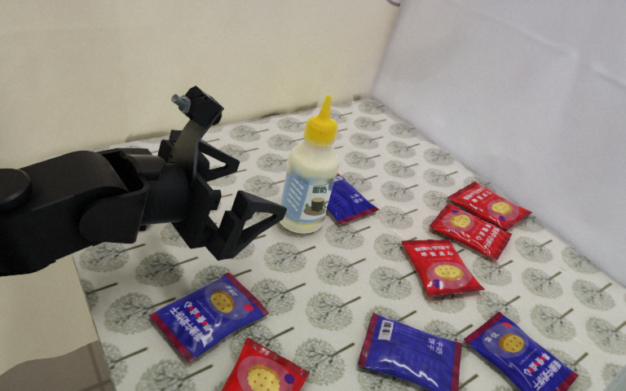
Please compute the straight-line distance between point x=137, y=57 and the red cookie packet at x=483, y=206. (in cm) 52.5
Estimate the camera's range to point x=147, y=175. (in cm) 41.3
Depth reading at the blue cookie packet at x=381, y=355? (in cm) 46.3
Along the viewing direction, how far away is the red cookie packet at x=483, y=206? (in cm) 68.7
